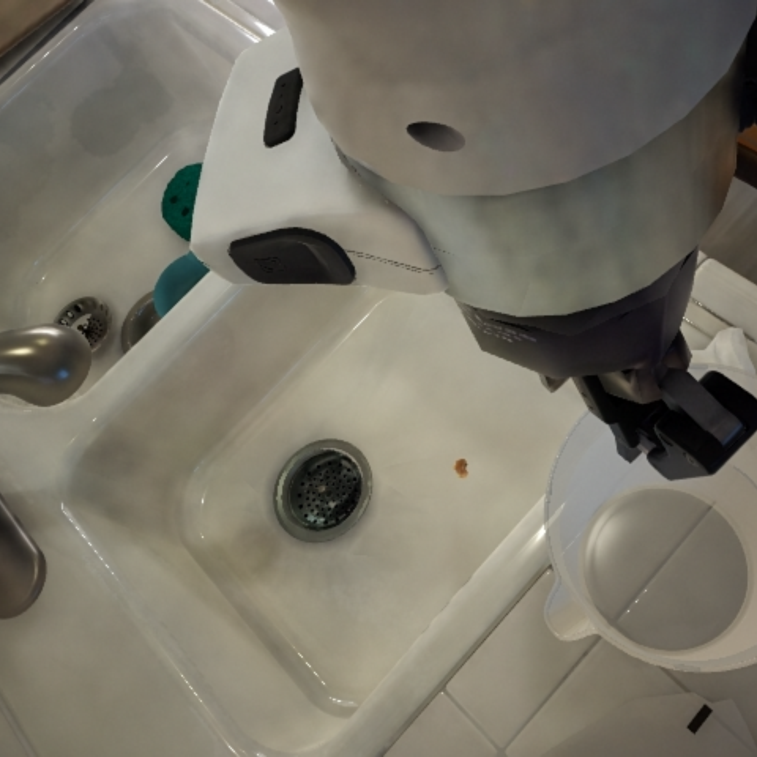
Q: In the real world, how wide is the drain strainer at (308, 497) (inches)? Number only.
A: 3.2
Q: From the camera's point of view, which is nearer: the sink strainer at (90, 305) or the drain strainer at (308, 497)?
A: drain strainer
